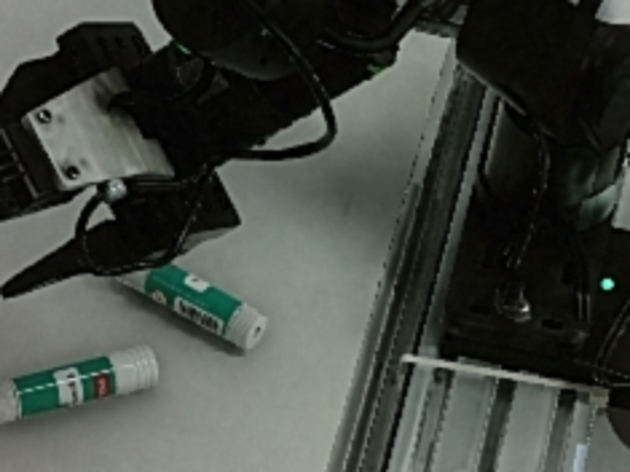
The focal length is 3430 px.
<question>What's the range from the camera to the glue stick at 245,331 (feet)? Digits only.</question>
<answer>5.4</answer>
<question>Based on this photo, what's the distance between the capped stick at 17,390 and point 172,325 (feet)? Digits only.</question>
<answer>0.3</answer>
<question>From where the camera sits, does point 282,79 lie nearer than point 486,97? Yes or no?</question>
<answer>Yes.</answer>
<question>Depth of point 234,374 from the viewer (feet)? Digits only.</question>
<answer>5.4</answer>
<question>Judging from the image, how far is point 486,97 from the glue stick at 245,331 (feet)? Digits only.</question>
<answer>0.7</answer>
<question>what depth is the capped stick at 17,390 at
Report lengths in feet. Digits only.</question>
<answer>5.3</answer>
